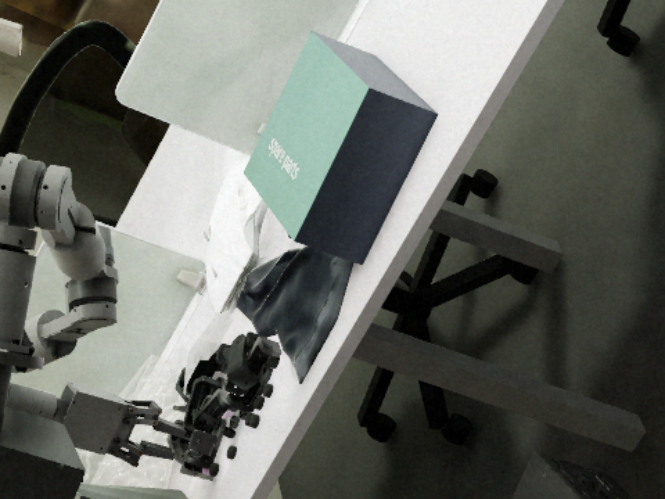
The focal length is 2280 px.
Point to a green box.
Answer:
(383, 162)

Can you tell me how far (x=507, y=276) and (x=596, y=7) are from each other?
23.09 inches

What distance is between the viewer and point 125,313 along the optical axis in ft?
13.385

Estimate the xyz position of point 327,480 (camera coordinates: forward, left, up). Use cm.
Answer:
(516.0, 1.1, -52.1)

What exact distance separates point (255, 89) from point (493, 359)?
1008 millimetres

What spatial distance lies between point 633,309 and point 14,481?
1626 mm

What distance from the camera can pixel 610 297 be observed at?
4289 mm

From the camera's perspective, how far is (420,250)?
511.0 centimetres

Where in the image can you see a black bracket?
(262, 351)

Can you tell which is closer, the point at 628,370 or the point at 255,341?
the point at 255,341

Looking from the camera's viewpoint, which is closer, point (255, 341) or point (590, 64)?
point (255, 341)

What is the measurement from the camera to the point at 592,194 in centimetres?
448.0

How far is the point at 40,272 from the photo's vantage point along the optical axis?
13.137 feet

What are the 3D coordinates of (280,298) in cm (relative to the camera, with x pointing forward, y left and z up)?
(371.4, 8.5, -8.0)

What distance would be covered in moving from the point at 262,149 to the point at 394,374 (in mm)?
1422

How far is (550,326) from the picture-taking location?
4.460m

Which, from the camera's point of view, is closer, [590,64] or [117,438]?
[117,438]

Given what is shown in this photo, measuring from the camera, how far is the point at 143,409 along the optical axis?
3596 millimetres

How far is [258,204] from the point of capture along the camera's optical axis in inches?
153.64

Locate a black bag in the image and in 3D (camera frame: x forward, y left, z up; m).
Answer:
(298,304), at (3.628, 0.054, -0.087)
